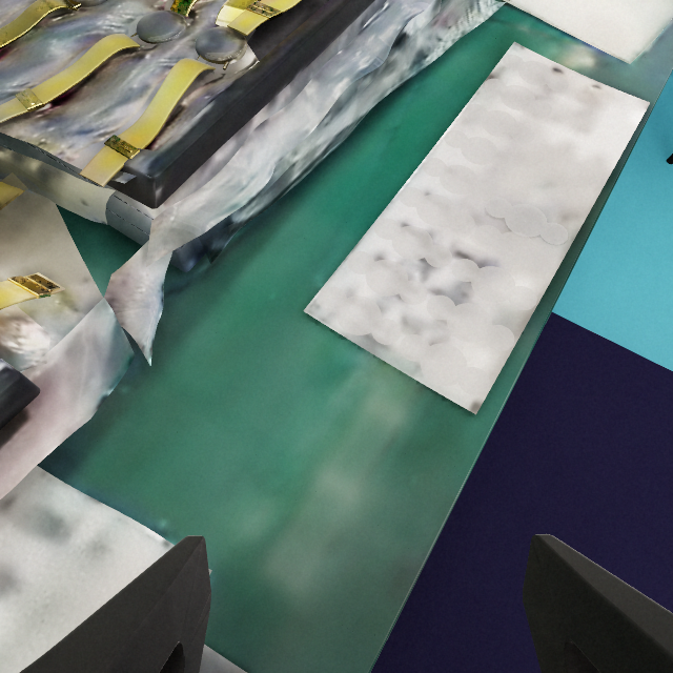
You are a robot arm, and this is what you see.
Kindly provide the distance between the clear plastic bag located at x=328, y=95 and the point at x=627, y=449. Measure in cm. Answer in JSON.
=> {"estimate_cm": 105.8}
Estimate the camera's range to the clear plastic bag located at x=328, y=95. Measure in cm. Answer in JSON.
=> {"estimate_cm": 41.2}
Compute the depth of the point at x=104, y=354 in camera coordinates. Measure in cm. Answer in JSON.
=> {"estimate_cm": 34.7}
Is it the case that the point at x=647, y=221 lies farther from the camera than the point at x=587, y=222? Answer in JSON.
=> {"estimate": true}
